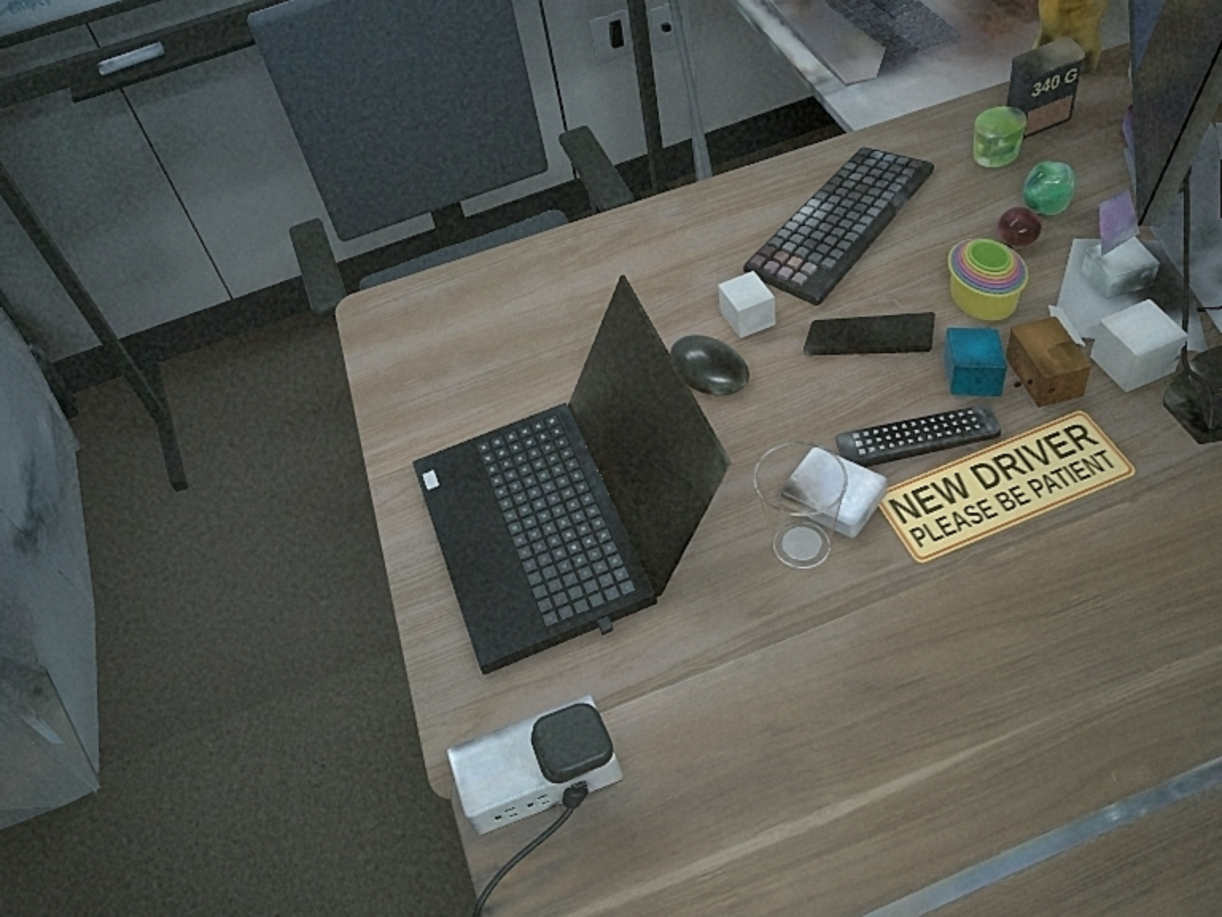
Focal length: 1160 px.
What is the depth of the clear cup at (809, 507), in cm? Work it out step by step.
Real size: about 13.3 cm
Edges: (789, 442), (825, 558)
Apparent size = sqrt((825 - 789)^2 + (558 - 442)^2) = 121 px
Depth = focal length * real size / apparent size = 1160 * 13.3 / 121 = 127.5 cm
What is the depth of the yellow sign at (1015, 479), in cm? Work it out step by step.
Real size: about 26.4 cm
Edges: (895, 529), (1108, 441)
Apparent size = sqrt((1108 - 895)^2 + (529 - 441)^2) = 230 px
Depth = focal length * real size / apparent size = 1160 * 26.4 / 230 = 133.1 cm
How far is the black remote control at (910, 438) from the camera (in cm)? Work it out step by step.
Real size: about 18.1 cm
Edges: (838, 453), (997, 421)
Apparent size = sqrt((997 - 838)^2 + (453 - 421)^2) = 162 px
Depth = focal length * real size / apparent size = 1160 * 18.1 / 162 = 129.6 cm
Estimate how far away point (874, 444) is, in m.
1.305
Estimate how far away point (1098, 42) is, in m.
1.657
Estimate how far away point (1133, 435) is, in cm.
128.4
